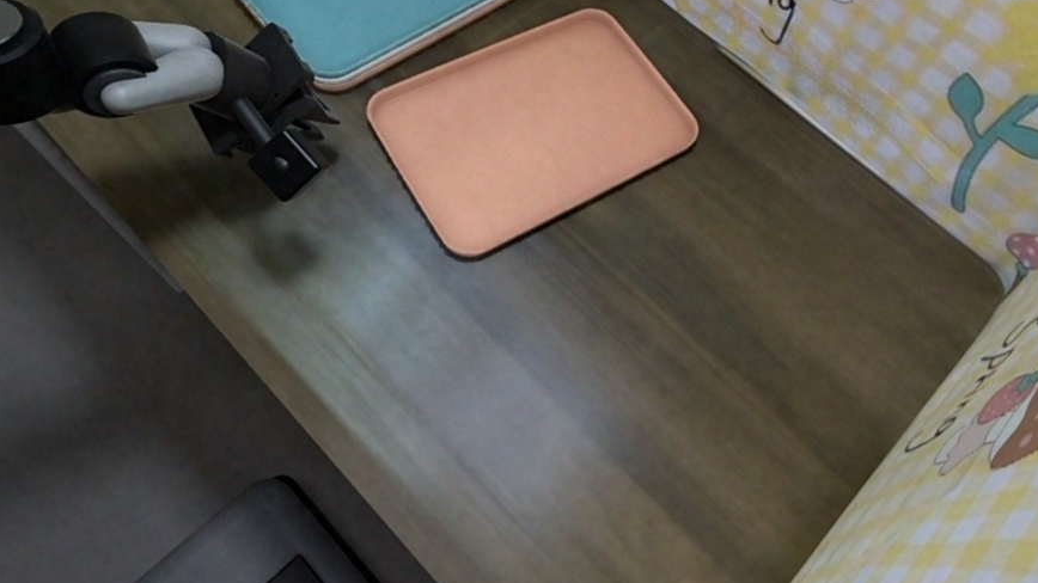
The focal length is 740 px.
<question>What's the physical length of the orange tray at pixel (547, 85)?</question>
<answer>12.0 inches</answer>
<question>How far does the white tray at pixel (422, 36) lie from the point of view of this shot?</question>
<answer>31.6 inches</answer>
<question>Tell me the distance from the viewpoint to the orange tray at pixel (547, 85).</question>
<answer>32.4 inches</answer>
